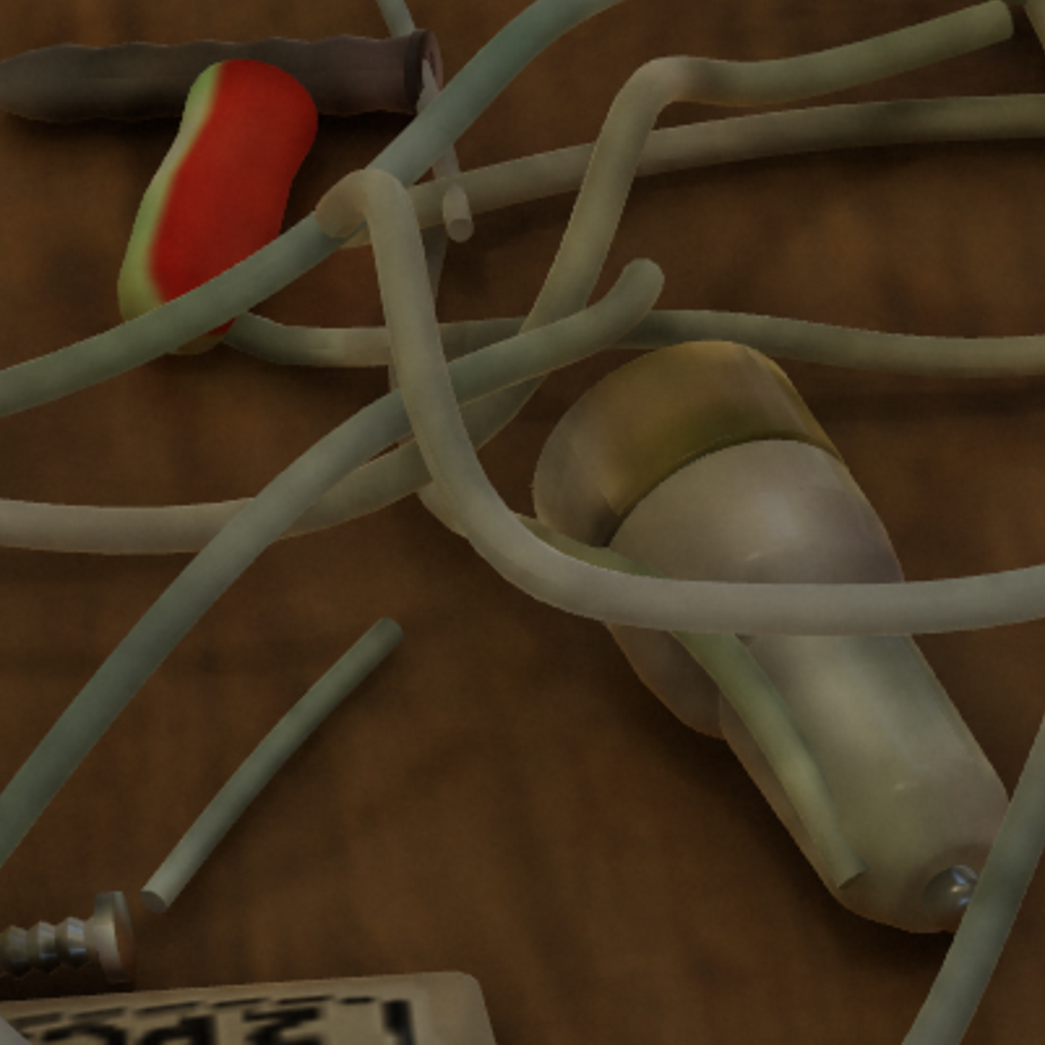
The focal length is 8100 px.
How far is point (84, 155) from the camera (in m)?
0.697
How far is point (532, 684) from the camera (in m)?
0.632
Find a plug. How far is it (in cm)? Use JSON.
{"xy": [678, 462], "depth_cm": 61.3}
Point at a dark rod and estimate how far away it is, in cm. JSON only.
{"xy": [61, 89], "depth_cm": 69.6}
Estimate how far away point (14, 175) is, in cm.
69.7
